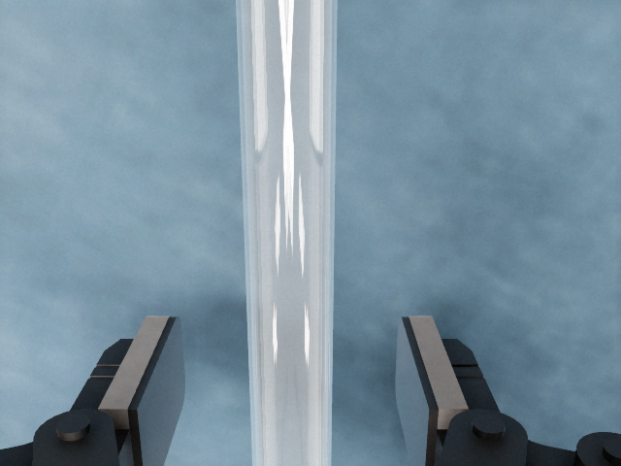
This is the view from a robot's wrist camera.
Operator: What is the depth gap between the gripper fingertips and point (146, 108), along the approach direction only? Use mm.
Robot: Approximately 21 mm.
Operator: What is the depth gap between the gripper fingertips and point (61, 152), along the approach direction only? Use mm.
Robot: Approximately 21 mm.
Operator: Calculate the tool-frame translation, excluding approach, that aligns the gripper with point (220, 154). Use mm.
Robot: 16 mm left / 41 mm up.
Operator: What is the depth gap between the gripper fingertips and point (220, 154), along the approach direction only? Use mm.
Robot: Approximately 21 mm.
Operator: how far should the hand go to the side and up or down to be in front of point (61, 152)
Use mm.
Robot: 51 mm left / 42 mm up.
